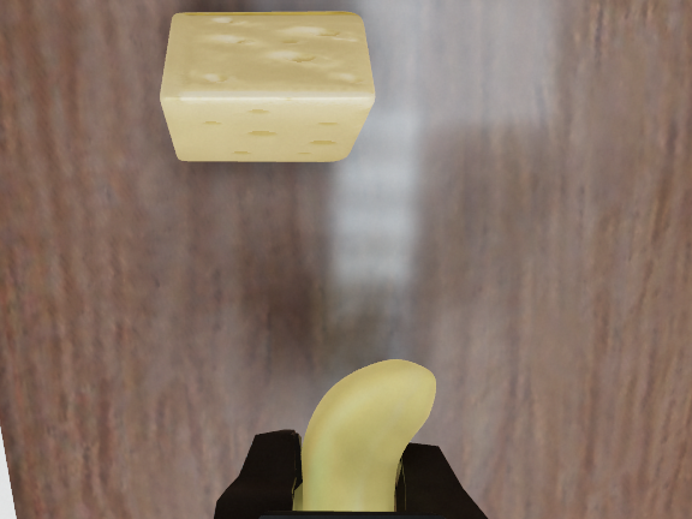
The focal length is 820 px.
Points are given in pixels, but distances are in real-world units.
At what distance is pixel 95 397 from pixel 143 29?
3.83 inches

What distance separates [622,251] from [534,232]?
23mm

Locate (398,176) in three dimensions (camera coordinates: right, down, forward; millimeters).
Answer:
(13, -20, 201)

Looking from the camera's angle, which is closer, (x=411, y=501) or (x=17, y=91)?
(x=411, y=501)

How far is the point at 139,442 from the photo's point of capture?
0.23 metres

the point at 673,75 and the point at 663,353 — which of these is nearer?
the point at 673,75

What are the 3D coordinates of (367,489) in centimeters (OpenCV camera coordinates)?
(0.4, 4.6, 16.5)

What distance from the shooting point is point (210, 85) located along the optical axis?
5.44 inches

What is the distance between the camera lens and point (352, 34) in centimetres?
16.9

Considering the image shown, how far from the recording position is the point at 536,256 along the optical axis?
0.683 ft

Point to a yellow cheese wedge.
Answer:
(236, 88)

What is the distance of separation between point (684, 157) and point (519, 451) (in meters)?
0.09

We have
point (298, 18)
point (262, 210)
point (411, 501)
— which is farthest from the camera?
point (262, 210)

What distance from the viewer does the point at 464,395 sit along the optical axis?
221mm

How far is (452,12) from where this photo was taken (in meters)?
0.19

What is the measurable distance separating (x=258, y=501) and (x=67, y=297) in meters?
0.09

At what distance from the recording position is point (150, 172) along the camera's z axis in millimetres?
201

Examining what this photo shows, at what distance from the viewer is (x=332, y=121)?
150mm
